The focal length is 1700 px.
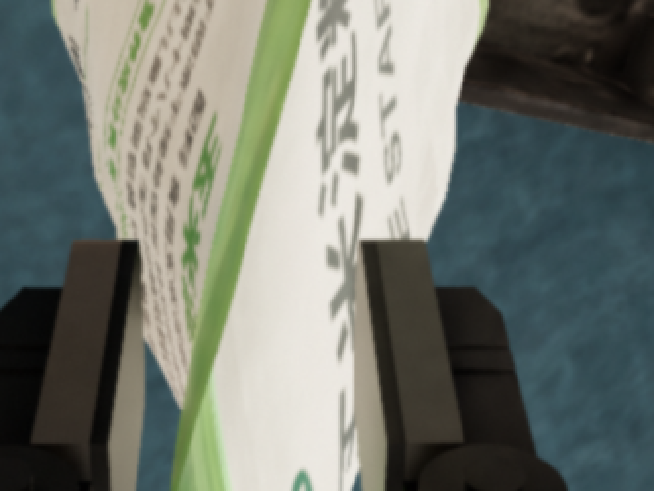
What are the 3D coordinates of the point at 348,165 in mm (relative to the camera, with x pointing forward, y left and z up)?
(209, -3, 10)

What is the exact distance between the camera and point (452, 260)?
0.467 m

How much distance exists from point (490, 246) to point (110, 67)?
0.855 ft

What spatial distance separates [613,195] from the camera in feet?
1.548

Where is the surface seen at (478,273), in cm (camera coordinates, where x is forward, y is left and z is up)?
(47.1, -4.2, -0.8)

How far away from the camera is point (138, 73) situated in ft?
0.684

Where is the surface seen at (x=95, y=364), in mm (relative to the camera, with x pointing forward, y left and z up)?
(154, 21, -11)

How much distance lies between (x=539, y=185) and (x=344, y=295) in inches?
10.13

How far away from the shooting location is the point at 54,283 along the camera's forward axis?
1.420ft

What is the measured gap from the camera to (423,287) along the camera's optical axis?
0.167 metres

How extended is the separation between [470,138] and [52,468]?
0.318 m

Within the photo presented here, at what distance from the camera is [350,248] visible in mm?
213

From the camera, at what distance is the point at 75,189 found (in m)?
0.421

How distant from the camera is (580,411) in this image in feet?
1.666

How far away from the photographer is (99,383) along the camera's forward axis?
0.152 meters
